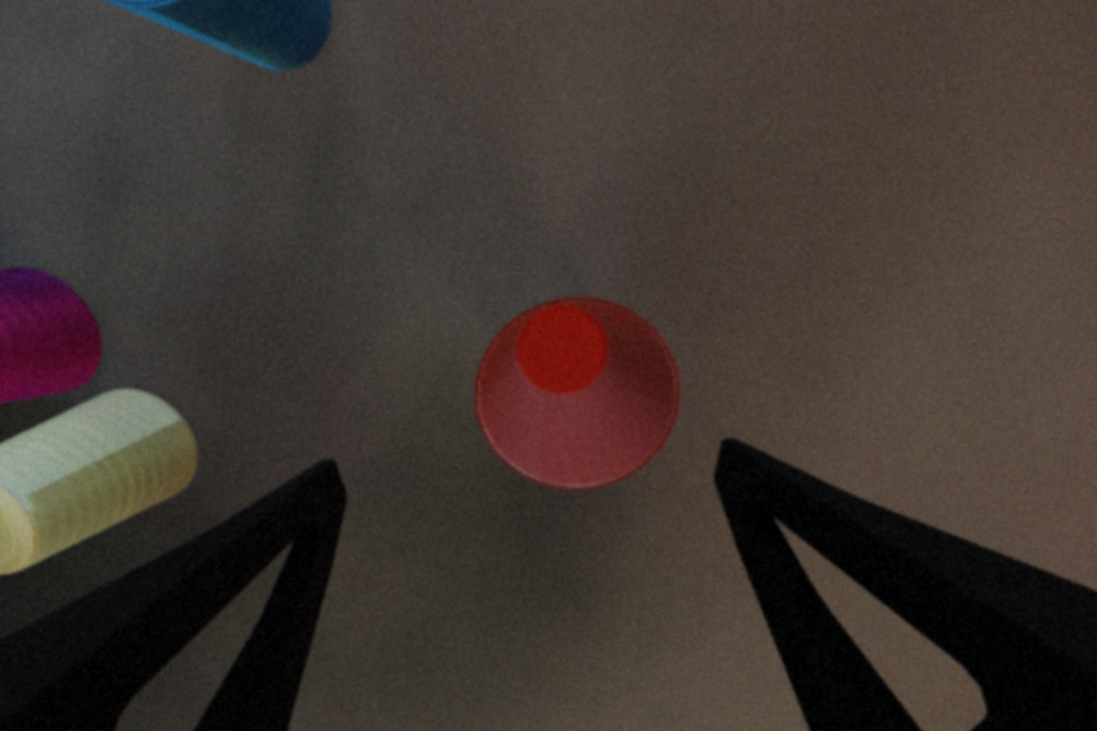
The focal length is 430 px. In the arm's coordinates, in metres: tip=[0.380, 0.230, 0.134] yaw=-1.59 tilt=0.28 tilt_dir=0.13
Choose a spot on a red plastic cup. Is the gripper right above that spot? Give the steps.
Red plastic cup: at (584, 406)
Spot straight below the gripper: (531, 351)
Error right in the image ≈ 0.027 m
Error up in the image ≈ -0.026 m
Image right, in the arm's axes = (cos(yaw), sin(yaw)) = (cos(-1.59), sin(-1.59)) = (-0.019, -1.000)
Image up, in the arm's axes = (-sin(yaw), cos(yaw)) = (1.000, -0.019)
Move = error right * image right + error up * image up = 0.027 * (-0.019, -1.000) + (-0.026) * (1.000, -0.019) = (-0.027, -0.027) m
Target = tip + move = (0.380, 0.230) + (-0.027, -0.027) = (0.353, 0.203) m
Distance to move = sqrt((-0.027)^2 + (-0.027)^2) = 0.038 m
Lined up (within 0.02 m)? 0.038 >= 0.02, so no
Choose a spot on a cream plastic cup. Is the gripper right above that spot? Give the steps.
Cream plastic cup: at (92, 453)
Spot straight below the gripper: (531, 351)
Error right in the image ≈ -0.222 m
Error up in the image ≈ -0.032 m
Image right, in the arm's axes = (cos(yaw), sin(yaw)) = (cos(-1.59), sin(-1.59)) = (-0.019, -1.000)
Image up, in the arm's axes = (-sin(yaw), cos(yaw)) = (1.000, -0.019)
Move = error right * image right + error up * image up = -0.222 * (-0.019, -1.000) + (-0.032) * (1.000, -0.019) = (-0.028, 0.223) m
Target = tip + move = (0.380, 0.230) + (-0.028, 0.223) = (0.352, 0.453) m
Distance to move = sqrt((-0.028)^2 + 0.223^2) = 0.225 m
Lined up (within 0.02 m)? 0.225 >= 0.02, so no
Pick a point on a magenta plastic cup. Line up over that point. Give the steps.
Magenta plastic cup: at (11, 323)
Spot straight below the gripper: (531, 351)
Error right in the image ≈ -0.259 m
Error up in the image ≈ 0.034 m
Image right, in the arm's axes = (cos(yaw), sin(yaw)) = (cos(-1.59), sin(-1.59)) = (-0.019, -1.000)
Image up, in the arm's axes = (-sin(yaw), cos(yaw)) = (1.000, -0.019)
Move = error right * image right + error up * image up = -0.259 * (-0.019, -1.000) + 0.034 * (1.000, -0.019) = (0.039, 0.258) m
Target = tip + move = (0.380, 0.230) + (0.039, 0.258) = (0.419, 0.488) m
Distance to move = sqrt(0.039^2 + 0.258^2) = 0.261 m
Already lined up (within 0.02 m)? 0.261 >= 0.02, so no
